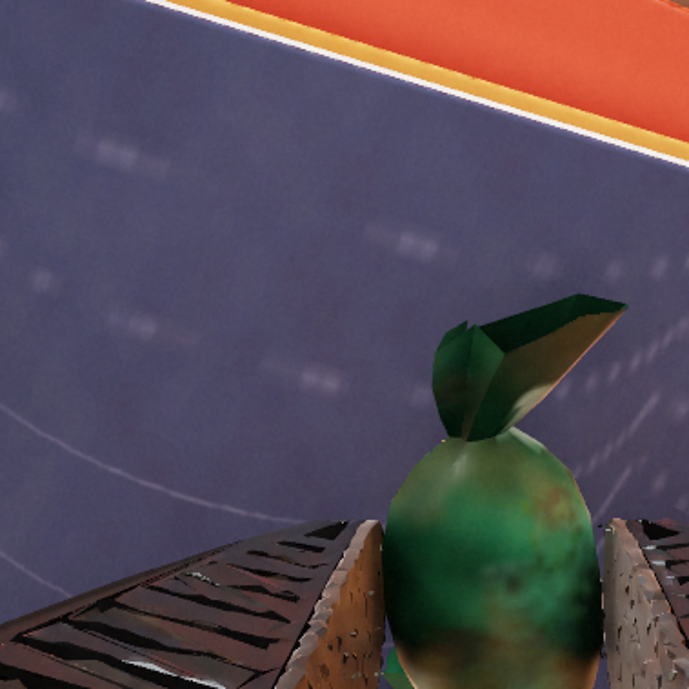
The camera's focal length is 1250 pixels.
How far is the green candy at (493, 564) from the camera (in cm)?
9.7
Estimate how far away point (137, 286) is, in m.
0.151
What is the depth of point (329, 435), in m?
0.154
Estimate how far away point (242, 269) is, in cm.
14.9
